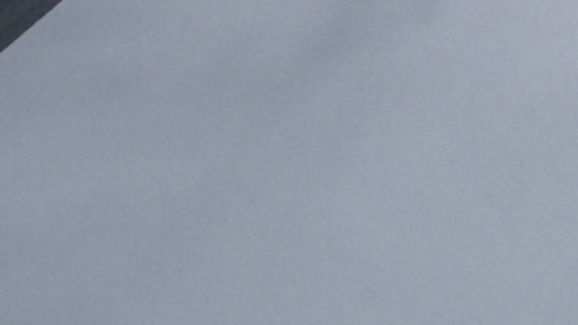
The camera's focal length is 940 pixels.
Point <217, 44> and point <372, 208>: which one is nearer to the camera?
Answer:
Point <372, 208>
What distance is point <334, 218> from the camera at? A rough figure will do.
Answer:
70 cm
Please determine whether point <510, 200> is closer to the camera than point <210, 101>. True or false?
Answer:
True
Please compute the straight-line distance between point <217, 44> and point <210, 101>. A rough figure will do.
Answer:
10 cm
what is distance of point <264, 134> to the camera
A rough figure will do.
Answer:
79 cm
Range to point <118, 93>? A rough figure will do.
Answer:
87 cm
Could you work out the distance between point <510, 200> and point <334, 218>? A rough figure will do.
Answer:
13 cm
